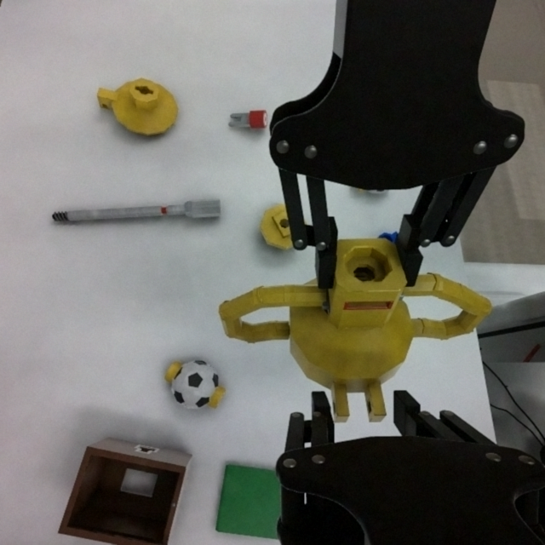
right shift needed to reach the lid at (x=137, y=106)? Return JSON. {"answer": false}
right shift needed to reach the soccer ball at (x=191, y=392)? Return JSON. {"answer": false}
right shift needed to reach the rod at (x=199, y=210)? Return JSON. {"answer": false}
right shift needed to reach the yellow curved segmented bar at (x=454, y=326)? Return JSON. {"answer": true}
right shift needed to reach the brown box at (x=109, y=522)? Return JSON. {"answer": false}
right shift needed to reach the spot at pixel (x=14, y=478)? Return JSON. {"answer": false}
